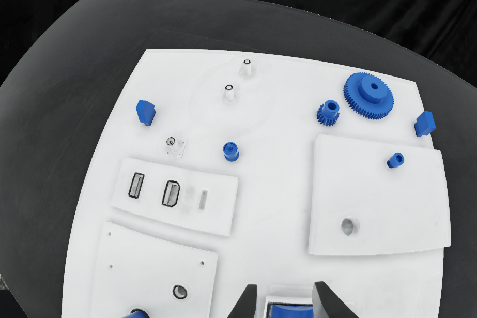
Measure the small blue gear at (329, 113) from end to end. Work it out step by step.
Actual span ≈ 2.2 cm
Endpoints: (318, 108), (338, 117)
Apparent span = sqrt((338 - 318)^2 + (117 - 108)^2) = 22 px
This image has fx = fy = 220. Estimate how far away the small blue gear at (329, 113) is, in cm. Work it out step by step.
Depth = focal length * actual span / apparent span = 220 * 2.2 / 22 = 22.0 cm
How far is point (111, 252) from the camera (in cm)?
14.4
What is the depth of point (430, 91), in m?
0.26
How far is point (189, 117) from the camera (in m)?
0.22
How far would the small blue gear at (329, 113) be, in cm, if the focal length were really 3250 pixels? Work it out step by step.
Depth = focal length * actual span / apparent span = 3250 * 2.2 / 22 = 325.0 cm
